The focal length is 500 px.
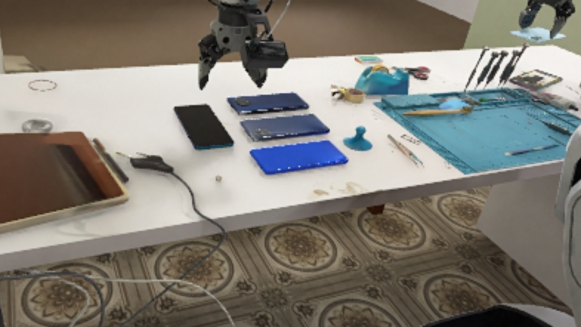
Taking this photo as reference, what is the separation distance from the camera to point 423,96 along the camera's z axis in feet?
3.888

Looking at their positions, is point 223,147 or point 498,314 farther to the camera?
point 498,314

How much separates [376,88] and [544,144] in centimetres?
35.8

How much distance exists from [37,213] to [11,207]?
3.9 centimetres

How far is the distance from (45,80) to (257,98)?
45.5 centimetres

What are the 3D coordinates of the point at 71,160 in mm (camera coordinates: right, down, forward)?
(-345, -5, 758)

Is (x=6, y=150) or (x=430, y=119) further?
(x=430, y=119)

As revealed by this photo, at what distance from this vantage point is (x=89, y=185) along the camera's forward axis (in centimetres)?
71.1

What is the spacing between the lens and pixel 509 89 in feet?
4.294

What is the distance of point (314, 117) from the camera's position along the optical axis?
1.019 metres

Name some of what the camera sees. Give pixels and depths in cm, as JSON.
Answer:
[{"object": "blue work mat", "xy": [469, 139], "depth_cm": 105.1}, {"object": "blue tape dispenser", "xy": [379, 85], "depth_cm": 117.4}, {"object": "brown rectangular panel", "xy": [62, 184], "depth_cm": 70.4}, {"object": "dark blue phone", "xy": [297, 130], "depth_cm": 96.1}, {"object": "black screen phone", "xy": [207, 130], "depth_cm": 91.7}]

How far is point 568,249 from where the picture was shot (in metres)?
0.804

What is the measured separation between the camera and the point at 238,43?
820 mm

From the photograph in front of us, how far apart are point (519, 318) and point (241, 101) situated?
0.824 m

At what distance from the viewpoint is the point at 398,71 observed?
120.7cm

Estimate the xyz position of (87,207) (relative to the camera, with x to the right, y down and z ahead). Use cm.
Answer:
(-28.4, 6.2, 67.8)

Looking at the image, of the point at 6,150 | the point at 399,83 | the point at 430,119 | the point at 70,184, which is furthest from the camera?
the point at 399,83

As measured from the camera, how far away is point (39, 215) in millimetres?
642
